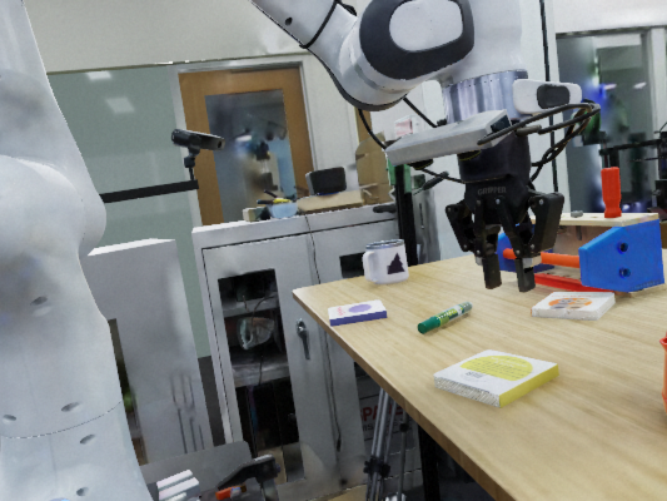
**What's the camera's distance to the spot at (456, 137) (meters)?**
about 0.467 m

**Of the spot at (511, 56) and the spot at (0, 40), which is a longer way from the camera?**
the spot at (511, 56)

**So how far away from us is the spot at (363, 102) in this picture (meters)?**
about 0.606 m

**What distance separates the green marker at (459, 308) from the camera (meters)?**
about 0.814 m

